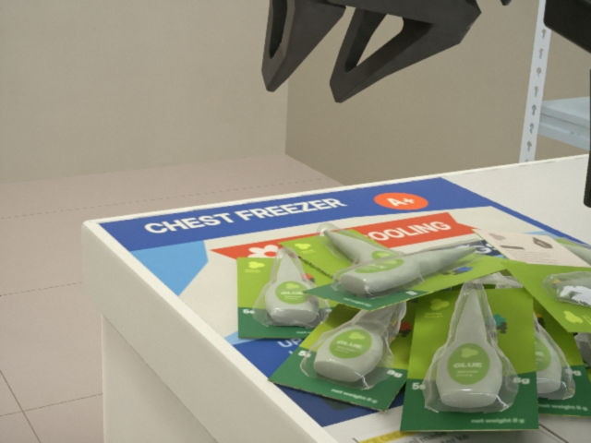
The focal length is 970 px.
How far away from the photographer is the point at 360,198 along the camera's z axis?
2.473 ft

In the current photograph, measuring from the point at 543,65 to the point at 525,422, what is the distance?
5.163 ft

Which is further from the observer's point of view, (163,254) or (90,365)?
(90,365)

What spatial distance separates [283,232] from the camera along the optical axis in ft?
2.21

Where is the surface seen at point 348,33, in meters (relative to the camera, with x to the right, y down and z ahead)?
(0.025, -0.088, 0.453)

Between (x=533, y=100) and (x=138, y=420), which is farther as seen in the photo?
(x=533, y=100)

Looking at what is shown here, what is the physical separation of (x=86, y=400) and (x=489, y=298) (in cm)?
167.8

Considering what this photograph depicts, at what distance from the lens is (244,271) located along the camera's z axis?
1.963 feet

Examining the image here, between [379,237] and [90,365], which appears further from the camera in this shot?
[90,365]

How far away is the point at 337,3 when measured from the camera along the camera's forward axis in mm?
373

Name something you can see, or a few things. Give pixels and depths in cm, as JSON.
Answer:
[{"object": "green glue packet", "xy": [572, 304], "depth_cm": 51.1}]

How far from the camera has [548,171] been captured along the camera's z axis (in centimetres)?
85.4

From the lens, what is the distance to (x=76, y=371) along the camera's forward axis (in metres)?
2.18

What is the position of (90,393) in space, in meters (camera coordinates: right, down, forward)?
(-0.441, 0.371, 2.089)

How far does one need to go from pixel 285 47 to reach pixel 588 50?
131mm

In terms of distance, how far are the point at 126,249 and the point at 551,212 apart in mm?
328

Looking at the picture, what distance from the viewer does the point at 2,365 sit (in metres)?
2.19

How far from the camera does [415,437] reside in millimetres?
432
